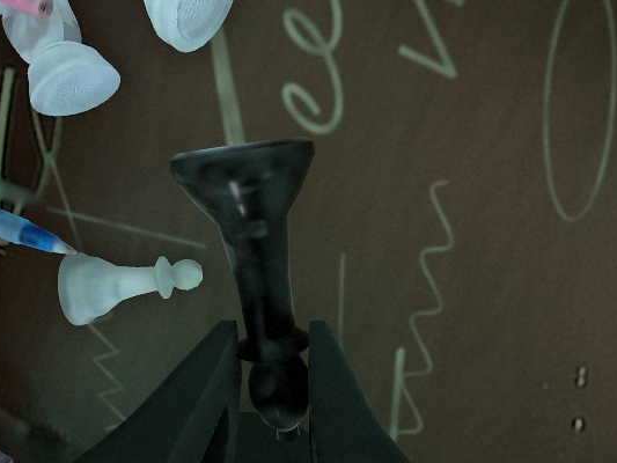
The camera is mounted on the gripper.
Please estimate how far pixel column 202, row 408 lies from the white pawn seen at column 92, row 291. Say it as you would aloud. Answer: ninety-one millimetres
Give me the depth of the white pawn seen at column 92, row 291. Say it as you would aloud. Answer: one hundred forty-five millimetres
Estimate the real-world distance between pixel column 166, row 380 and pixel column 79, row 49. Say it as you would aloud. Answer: one hundred two millimetres
